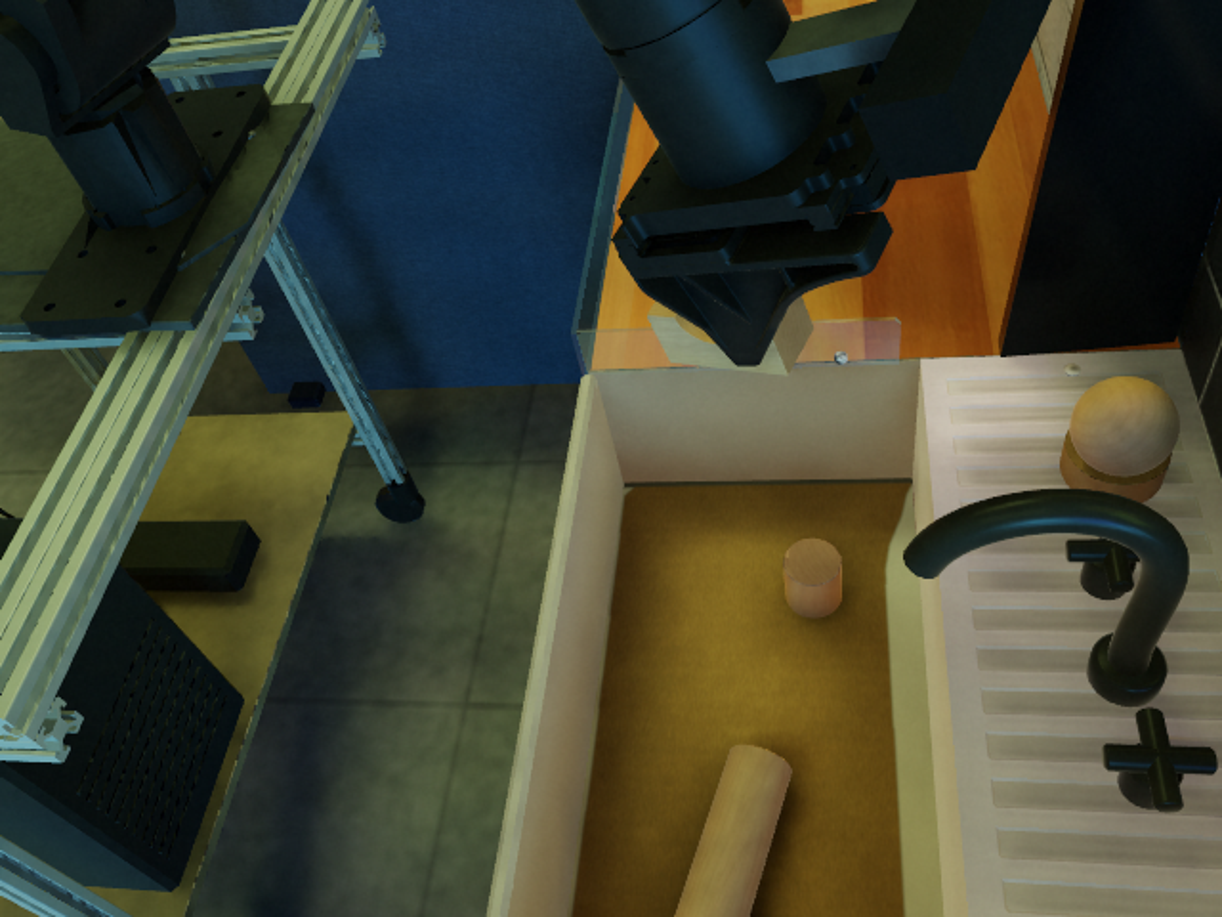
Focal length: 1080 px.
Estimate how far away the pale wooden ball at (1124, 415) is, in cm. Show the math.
True size ≈ 4.0 cm
Edge pixels: (1124, 376), (1124, 475)
Size in pixels = 475 − 376 = 99 px
Depth = focal length × true size / size in pixels = 1080 × 4.0 / 99 = 43.6 cm
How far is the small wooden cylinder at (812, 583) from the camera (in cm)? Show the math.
True size ≈ 4.1 cm
Edge pixels: (812, 538), (812, 618)
Size in pixels = 618 − 538 = 80 px
Depth = focal length × true size / size in pixels = 1080 × 4.1 / 80 = 55.4 cm
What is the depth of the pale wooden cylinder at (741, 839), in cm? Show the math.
True size ≈ 2.8 cm
Edge pixels: (704, 827), (769, 849)
Size in pixels = √((769 − 704)² + (849 − 827)²) = 69 px
Depth = focal length × true size / size in pixels = 1080 × 2.8 / 69 = 43.8 cm
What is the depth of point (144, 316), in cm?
52.3
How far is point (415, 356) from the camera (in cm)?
130.5
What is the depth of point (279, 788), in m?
1.03
